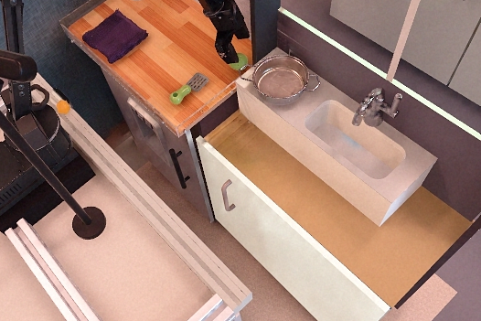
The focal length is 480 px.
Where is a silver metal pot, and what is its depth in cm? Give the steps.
Pixel: (280, 78)
Edges: (260, 97), (297, 58)
Apparent span = sqrt((297 - 260)^2 + (97 - 58)^2) = 54 px
True span ≈ 9.8 cm
Depth = focal length * true span / apparent span = 480 * 9.8 / 54 = 87.1 cm
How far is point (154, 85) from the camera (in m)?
0.935
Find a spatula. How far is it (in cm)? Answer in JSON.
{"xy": [176, 94], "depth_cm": 89.5}
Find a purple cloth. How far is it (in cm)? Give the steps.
Pixel: (116, 38)
Edges: (97, 49), (132, 21)
Apparent span = sqrt((132 - 97)^2 + (49 - 21)^2) = 45 px
True span ≈ 9.8 cm
Depth = focal length * true span / apparent span = 480 * 9.8 / 45 = 104.5 cm
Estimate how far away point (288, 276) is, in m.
1.084
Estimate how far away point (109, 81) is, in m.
1.145
